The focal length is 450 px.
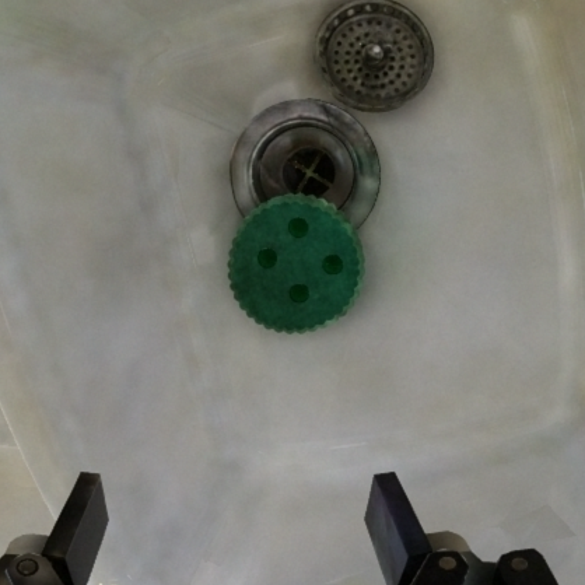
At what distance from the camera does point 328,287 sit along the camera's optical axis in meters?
0.311

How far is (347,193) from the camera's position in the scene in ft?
1.174

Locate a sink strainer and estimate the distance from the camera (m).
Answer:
(371, 55), 0.268 m

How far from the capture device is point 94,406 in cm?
24.0

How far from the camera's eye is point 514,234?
31.8cm

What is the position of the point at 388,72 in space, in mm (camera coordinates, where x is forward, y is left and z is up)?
(284, -71, 151)

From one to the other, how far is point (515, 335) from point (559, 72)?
0.206 metres

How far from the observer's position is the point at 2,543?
0.330 metres

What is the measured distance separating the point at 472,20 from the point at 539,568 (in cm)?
33.5

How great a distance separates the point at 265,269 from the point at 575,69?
0.268 m

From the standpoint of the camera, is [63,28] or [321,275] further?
[321,275]

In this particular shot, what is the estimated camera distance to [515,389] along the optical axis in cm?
35.2

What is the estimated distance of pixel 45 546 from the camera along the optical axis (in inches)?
3.57

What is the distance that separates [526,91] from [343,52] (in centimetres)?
14.4

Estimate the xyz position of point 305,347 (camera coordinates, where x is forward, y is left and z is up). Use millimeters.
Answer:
(368, -11, -45)

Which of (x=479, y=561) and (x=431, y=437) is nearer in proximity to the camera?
(x=479, y=561)

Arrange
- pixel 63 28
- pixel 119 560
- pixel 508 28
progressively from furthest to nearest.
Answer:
pixel 508 28 > pixel 119 560 > pixel 63 28

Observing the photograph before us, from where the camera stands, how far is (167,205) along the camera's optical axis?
13.38 inches

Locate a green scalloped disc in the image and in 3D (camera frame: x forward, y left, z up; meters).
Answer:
(301,289), at (0.352, -0.007, 0.003)
